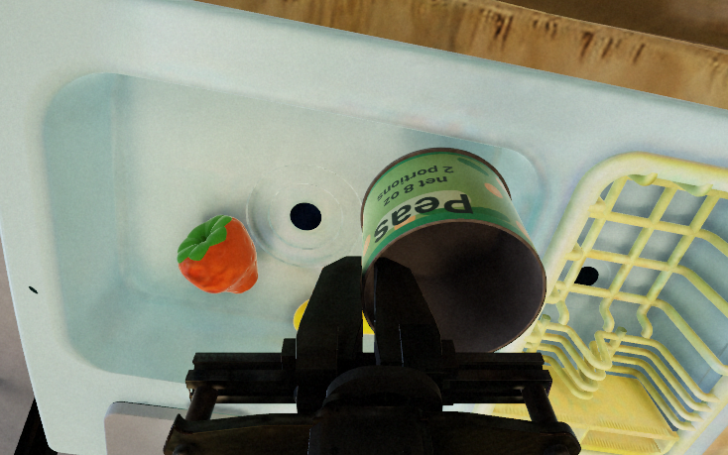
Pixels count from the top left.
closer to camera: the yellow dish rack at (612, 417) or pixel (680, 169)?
Pixel (680, 169) is nearer.

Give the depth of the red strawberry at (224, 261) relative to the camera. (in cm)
About 24.3 cm.

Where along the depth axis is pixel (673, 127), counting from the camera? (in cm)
It's roughly 19.1 cm from the lens.

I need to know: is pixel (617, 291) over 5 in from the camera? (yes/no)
yes

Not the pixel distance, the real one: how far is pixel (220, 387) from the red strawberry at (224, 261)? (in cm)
My estimate is 11.9 cm.

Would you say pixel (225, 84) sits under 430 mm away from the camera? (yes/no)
yes

